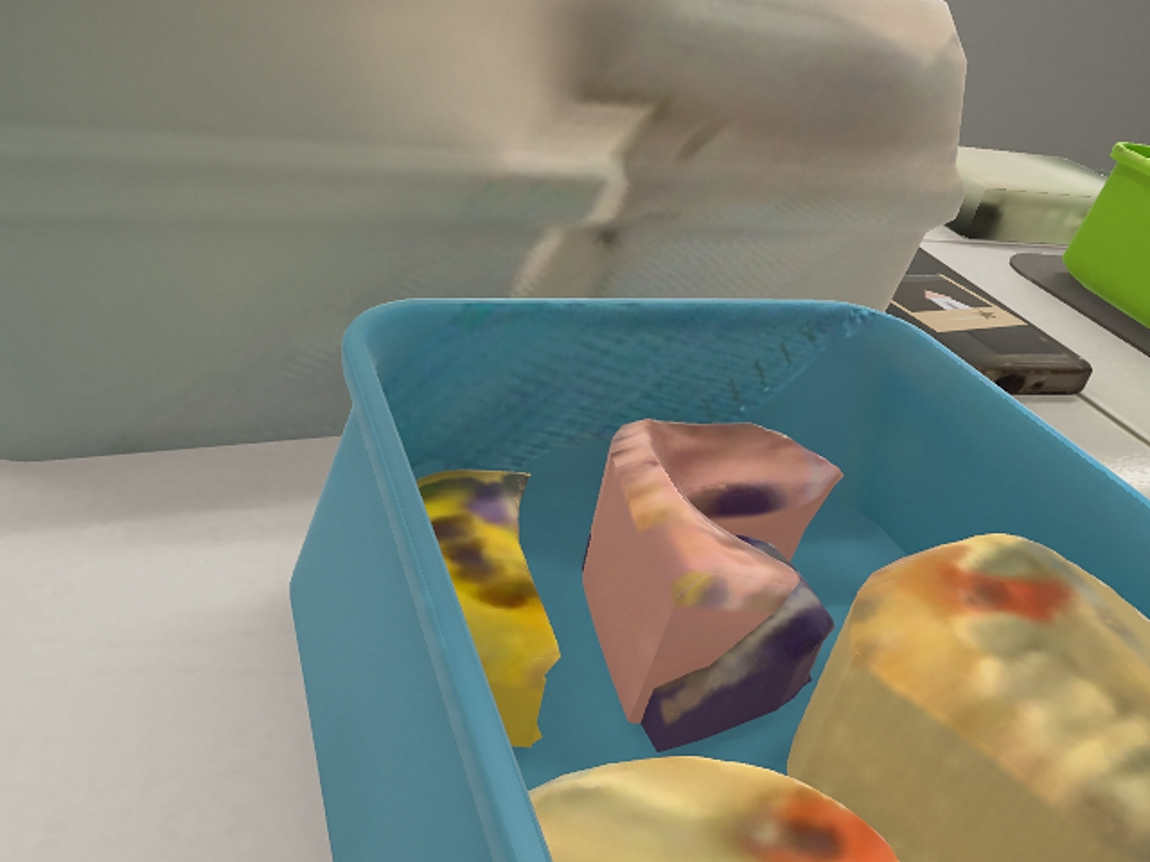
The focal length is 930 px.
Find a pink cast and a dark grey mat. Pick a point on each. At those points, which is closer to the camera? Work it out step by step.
Pink cast: pixel (744, 615), depth ~ 15.7 cm
Dark grey mat: pixel (1114, 322), depth ~ 42.4 cm
Comparison: 15.7 < 42.4
Closer: pink cast
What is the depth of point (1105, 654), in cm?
14.3
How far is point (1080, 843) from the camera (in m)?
0.124
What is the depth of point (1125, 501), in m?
0.161
